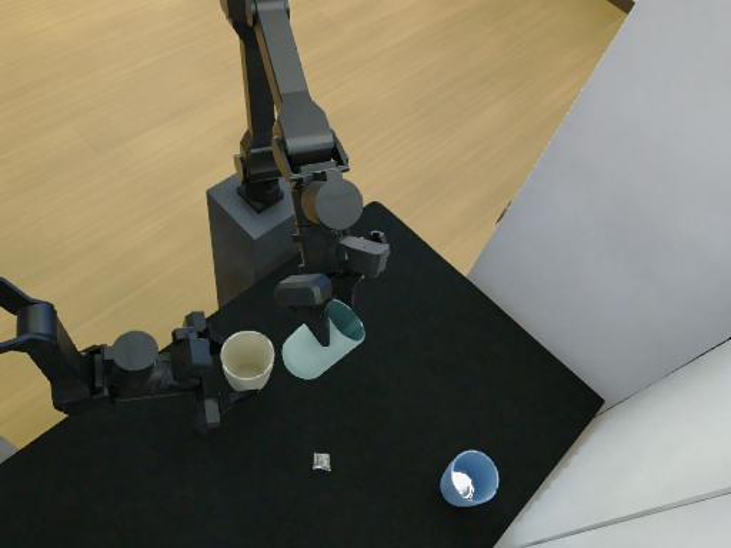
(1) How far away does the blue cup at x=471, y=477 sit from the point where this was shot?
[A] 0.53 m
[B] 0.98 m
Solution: [B]
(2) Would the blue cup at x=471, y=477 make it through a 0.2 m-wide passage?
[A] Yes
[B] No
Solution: [A]
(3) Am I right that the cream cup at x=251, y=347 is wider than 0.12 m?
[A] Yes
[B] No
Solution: [B]
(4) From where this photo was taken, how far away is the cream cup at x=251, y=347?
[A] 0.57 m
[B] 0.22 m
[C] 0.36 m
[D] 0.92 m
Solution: [D]
